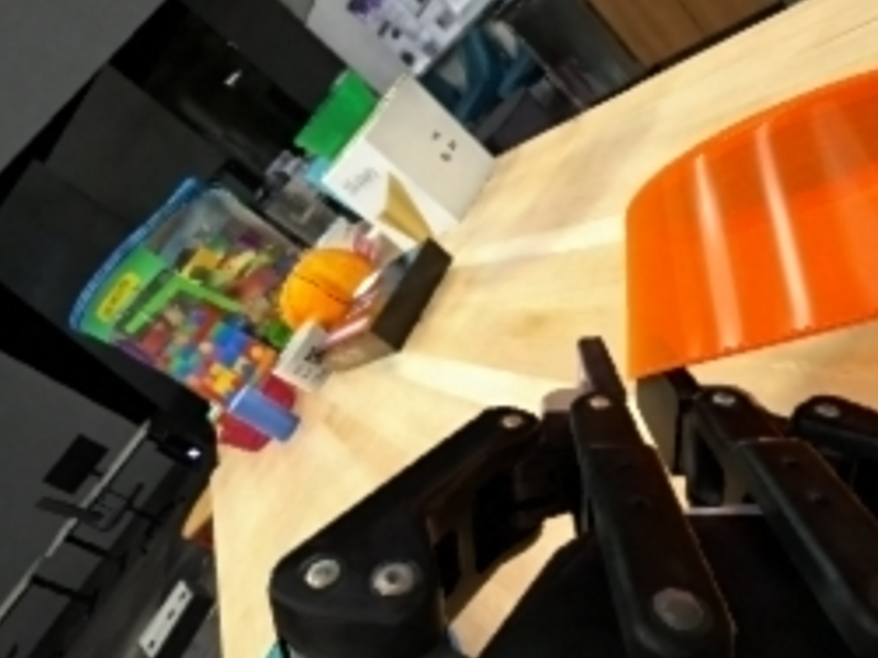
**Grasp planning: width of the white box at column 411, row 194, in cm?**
15.7 cm

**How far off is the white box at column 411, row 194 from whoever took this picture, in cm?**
73.3 cm

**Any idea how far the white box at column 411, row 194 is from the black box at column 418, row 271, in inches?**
5.7 in

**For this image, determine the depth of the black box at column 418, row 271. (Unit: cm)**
63.2 cm

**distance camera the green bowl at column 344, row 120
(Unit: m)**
0.722 m

